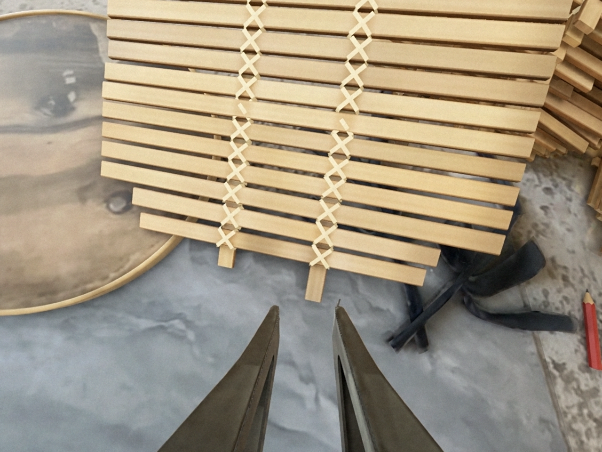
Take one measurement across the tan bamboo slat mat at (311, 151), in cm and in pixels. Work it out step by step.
Actual size ≈ 32.9 cm
Edges: (101, 151), (531, 151)
Size in pixels = 531 - 101 = 430 px
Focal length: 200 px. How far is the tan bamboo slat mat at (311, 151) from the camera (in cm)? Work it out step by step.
Distance from the camera = focal length × actual size / size in pixels = 200 × 32.9 / 430 = 15.3 cm
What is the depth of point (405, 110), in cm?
14.2
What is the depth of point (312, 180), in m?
0.154
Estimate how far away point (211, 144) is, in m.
0.161
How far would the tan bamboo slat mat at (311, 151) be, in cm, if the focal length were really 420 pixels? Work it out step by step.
Distance from the camera = focal length × actual size / size in pixels = 420 × 32.9 / 430 = 32.1 cm
